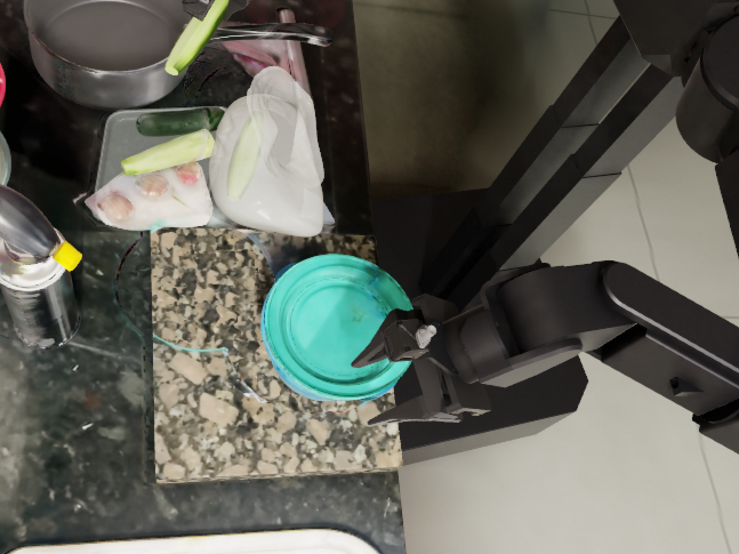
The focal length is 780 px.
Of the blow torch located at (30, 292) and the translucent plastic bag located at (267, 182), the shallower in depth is the blow torch.
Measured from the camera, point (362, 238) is 105.4 cm away.
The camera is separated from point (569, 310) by 60.6 cm.
